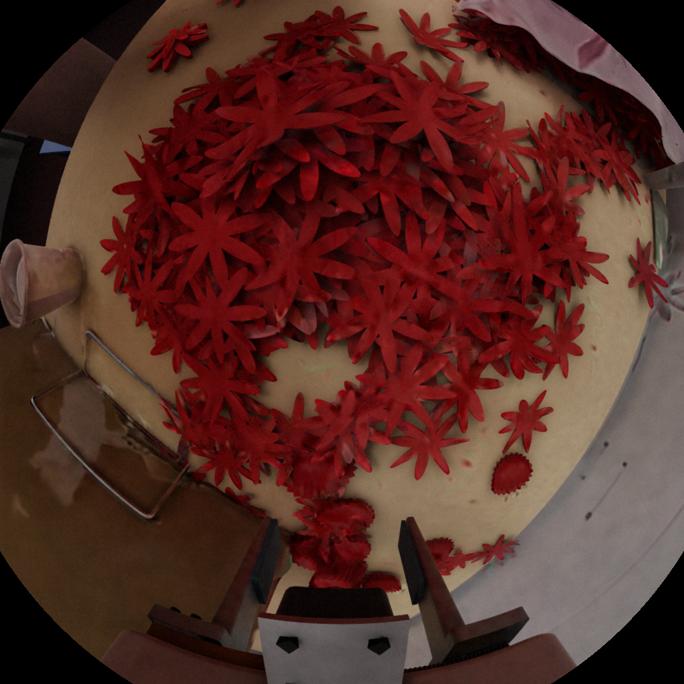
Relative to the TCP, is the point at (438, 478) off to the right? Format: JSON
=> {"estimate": true}
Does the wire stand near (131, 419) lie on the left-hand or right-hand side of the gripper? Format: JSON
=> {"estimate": "left"}
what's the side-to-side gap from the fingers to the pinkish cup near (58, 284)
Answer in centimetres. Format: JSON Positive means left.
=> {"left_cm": 23.1}
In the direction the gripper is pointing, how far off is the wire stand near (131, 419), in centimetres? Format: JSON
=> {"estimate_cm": 7.3}
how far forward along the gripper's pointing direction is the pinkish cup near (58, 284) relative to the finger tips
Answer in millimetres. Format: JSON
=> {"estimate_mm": 26}
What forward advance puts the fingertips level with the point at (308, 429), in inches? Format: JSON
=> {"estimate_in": 2.6}
